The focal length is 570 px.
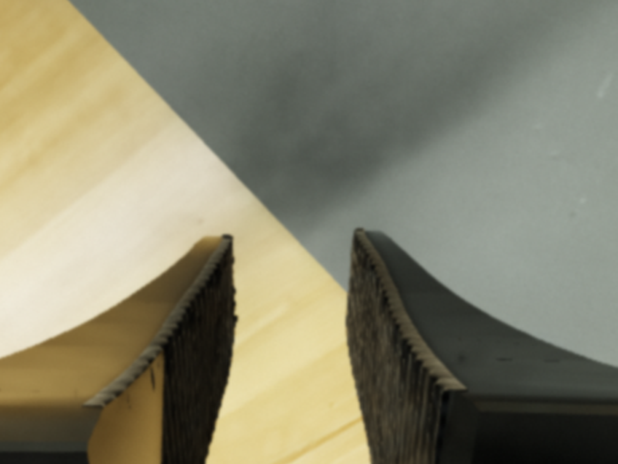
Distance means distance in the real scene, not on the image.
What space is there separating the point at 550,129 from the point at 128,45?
0.102m

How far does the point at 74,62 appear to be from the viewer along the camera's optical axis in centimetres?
12.5

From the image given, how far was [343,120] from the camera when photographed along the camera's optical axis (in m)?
0.134

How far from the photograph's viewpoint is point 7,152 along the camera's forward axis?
135mm

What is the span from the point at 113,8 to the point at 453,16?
0.244 feet

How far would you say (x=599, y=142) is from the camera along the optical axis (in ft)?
0.458

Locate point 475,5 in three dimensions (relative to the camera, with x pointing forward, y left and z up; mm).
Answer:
(122, -37, 50)

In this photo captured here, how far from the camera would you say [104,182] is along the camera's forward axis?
0.140m

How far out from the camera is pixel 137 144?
0.135 m

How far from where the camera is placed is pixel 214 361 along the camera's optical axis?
0.097 m

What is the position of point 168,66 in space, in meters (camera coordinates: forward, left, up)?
(0.125, 0.032, 0.038)

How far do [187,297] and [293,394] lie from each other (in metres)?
0.106

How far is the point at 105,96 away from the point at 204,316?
2.69 inches

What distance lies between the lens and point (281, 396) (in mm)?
179

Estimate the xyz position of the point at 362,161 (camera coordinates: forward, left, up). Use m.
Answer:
(0.139, -0.013, 0.018)

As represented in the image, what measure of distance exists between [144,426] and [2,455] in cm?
1.6

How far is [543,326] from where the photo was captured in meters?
0.169
